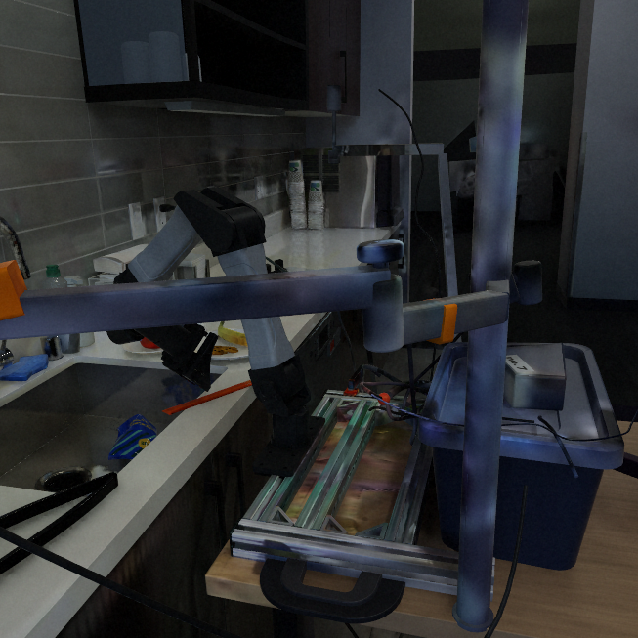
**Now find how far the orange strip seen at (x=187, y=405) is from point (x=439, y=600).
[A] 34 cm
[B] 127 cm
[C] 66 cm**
[C] 66 cm

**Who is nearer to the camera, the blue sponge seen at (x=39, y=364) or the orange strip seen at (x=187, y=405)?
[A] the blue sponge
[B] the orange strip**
[B] the orange strip

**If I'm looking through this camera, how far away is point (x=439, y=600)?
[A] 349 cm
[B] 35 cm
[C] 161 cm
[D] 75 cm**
[D] 75 cm

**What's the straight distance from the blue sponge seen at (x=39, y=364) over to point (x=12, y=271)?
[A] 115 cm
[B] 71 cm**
[A] 115 cm

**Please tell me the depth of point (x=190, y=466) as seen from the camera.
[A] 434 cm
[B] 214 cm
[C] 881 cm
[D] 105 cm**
[D] 105 cm

